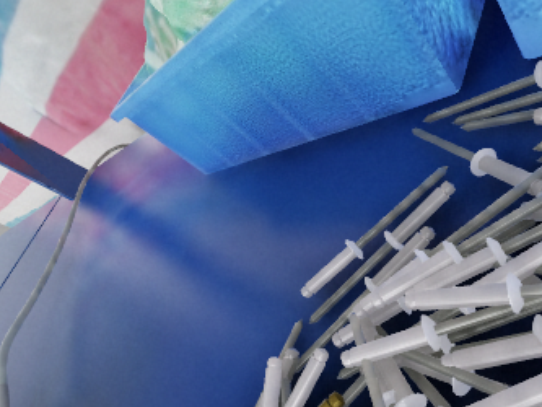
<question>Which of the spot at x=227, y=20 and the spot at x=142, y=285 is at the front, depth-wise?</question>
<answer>Should be the spot at x=227, y=20.</answer>
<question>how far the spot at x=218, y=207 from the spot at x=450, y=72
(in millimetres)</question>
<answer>Somewhere around 109 mm.</answer>
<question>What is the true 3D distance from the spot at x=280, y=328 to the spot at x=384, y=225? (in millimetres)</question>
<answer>Just about 39 mm.</answer>
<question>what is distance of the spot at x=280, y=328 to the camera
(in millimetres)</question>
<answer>It's about 103 mm away.</answer>
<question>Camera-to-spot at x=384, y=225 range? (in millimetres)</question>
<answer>Maybe 92 mm.</answer>
